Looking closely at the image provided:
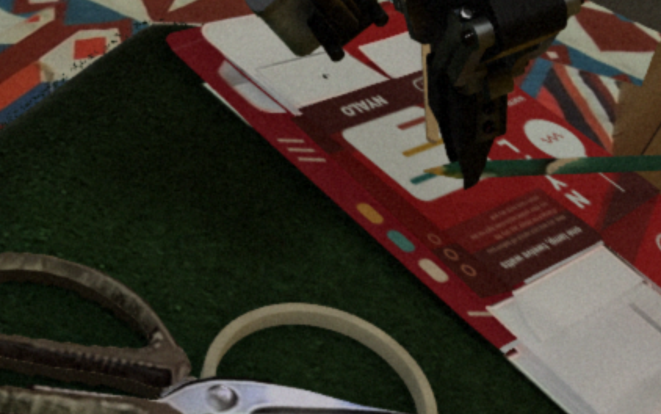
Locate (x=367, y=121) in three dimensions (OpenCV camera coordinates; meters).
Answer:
(0.018, -0.041, 0.514)

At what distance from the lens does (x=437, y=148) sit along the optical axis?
51.4cm

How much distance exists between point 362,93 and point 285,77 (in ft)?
0.130

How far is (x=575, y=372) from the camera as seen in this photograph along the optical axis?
0.427 metres

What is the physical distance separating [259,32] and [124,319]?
21.5 cm

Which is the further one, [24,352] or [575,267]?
[575,267]

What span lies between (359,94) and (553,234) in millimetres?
118

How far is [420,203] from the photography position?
476mm

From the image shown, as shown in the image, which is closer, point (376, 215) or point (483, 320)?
point (483, 320)

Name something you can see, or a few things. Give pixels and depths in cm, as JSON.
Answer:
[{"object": "green pencil", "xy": [512, 171], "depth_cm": 46.0}, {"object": "beige ring", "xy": [425, 392], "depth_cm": 39.8}]

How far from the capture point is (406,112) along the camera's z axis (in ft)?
1.740

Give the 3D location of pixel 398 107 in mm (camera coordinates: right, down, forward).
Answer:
(34, -49, 532)

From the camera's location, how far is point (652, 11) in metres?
1.508

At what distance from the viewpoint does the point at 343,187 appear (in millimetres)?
483

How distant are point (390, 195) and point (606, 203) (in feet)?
0.370

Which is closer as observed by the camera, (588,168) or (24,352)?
(24,352)

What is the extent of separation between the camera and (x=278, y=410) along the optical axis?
1.204 ft

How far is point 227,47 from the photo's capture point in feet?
1.754
